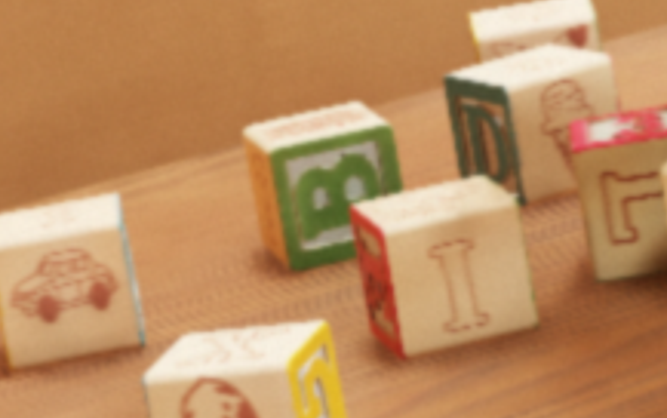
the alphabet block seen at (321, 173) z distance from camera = 116 centimetres.
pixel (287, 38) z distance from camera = 132 centimetres.
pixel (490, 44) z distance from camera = 124 centimetres.
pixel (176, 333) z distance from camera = 113 centimetres.
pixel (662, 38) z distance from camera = 134 centimetres.
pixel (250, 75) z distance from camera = 131 centimetres.
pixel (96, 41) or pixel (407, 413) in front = Pixel (407, 413).
